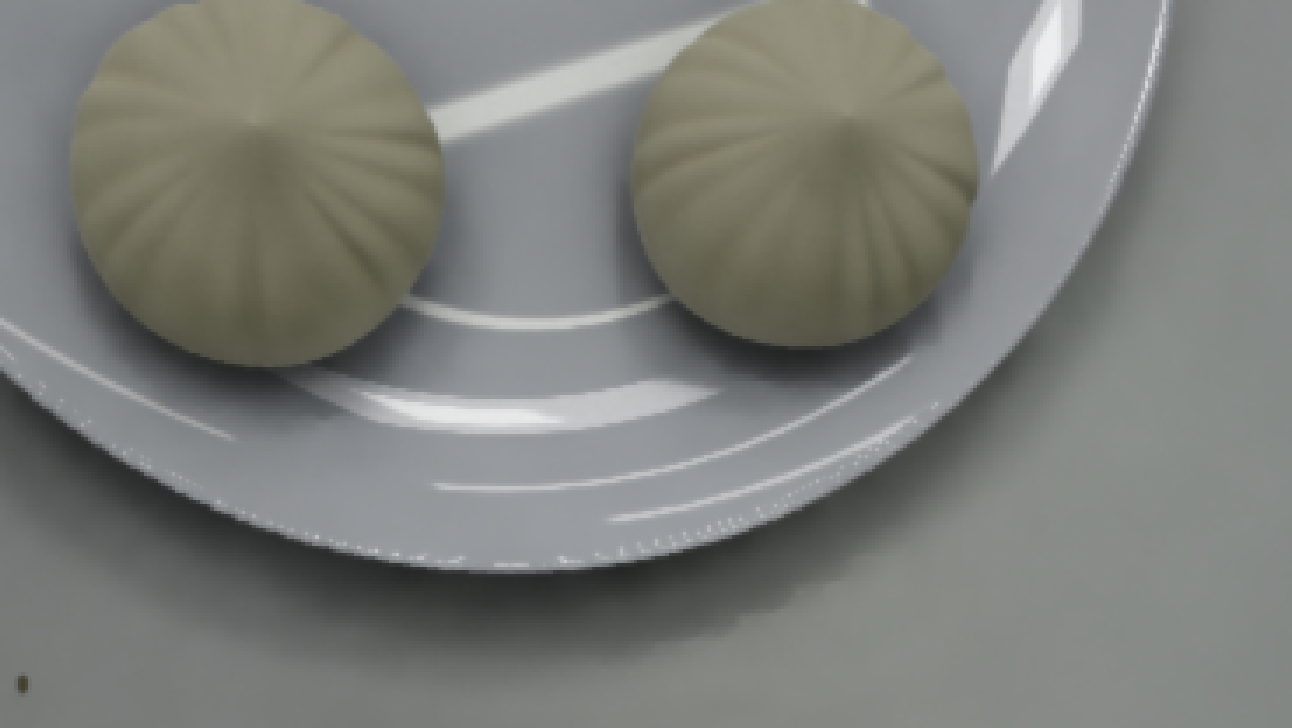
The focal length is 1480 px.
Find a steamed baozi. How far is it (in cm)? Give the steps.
Pixel: (271, 120)
Edge pixels: (70, 180), (444, 180)
Size in pixels = 444 - 70 = 374 px
Real size ≈ 7.5 cm
Depth = focal length × real size / size in pixels = 1480 × 7.5 / 374 = 29.7 cm
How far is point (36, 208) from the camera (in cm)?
31.7
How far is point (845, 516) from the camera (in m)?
0.361
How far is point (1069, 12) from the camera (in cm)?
34.7
